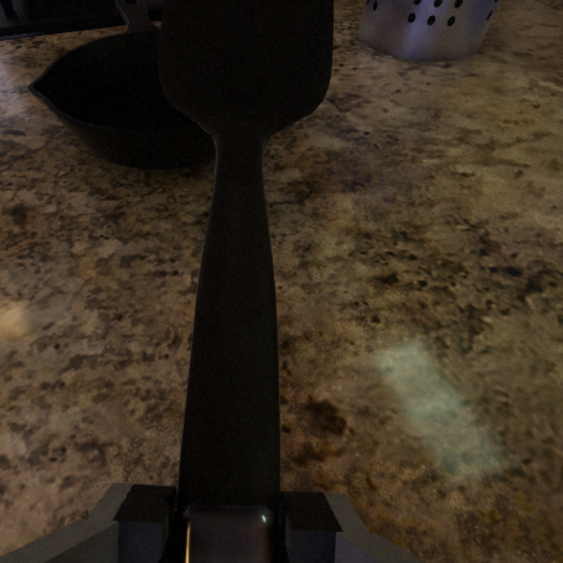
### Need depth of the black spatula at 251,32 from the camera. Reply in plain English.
The depth of the black spatula at 251,32 is 19.9 centimetres.

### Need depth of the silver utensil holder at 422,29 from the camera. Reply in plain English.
The depth of the silver utensil holder at 422,29 is 35.2 centimetres.

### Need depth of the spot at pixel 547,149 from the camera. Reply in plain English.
The depth of the spot at pixel 547,149 is 28.3 centimetres.

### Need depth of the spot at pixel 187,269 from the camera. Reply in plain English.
The depth of the spot at pixel 187,269 is 17.7 centimetres.

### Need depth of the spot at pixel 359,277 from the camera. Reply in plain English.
The depth of the spot at pixel 359,277 is 18.6 centimetres.

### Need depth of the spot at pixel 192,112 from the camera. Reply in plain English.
The depth of the spot at pixel 192,112 is 16.5 centimetres.

